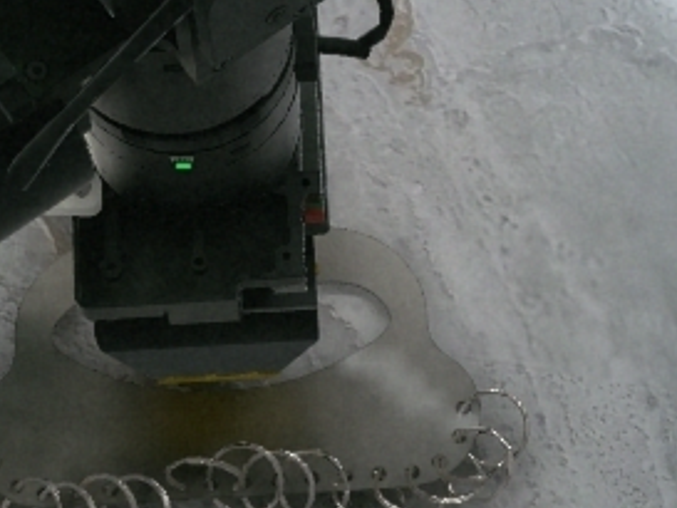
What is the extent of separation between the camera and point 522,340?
2.643ft

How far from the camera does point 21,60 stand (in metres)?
0.590

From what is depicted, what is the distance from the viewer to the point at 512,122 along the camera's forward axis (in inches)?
32.69

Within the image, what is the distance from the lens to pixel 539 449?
793 millimetres

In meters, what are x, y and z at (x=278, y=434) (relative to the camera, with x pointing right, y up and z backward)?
(-0.017, -0.052, -0.790)

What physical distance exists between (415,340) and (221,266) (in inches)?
4.33

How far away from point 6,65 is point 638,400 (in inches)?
10.82

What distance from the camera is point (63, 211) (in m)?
0.707

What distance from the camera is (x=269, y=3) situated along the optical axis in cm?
56.8

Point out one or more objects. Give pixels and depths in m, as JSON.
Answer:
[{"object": "grey key holder", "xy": [38, 397], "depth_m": 0.796}]

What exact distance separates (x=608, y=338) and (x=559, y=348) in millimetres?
15

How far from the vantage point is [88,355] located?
805 mm

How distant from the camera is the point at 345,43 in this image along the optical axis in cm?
68.2

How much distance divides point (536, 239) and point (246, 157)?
6.28 inches

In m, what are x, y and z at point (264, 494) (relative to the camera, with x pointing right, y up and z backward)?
(-0.021, -0.068, -0.783)
